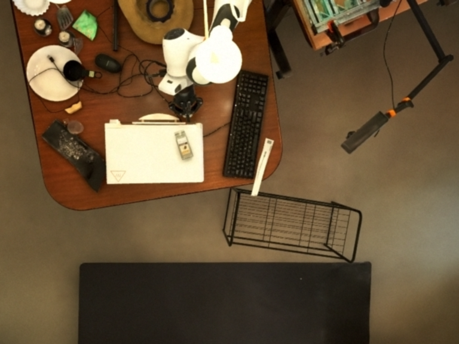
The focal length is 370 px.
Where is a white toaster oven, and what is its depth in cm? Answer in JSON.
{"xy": [138, 143], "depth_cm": 137.4}
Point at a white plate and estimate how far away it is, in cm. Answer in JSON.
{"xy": [46, 80], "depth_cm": 151.7}
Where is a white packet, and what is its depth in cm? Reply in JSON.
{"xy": [259, 175], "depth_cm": 162.9}
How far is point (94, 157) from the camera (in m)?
1.534
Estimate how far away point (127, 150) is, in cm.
137.1
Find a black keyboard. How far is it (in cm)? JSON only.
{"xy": [238, 134], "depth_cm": 159.4}
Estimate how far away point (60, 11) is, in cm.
150.6
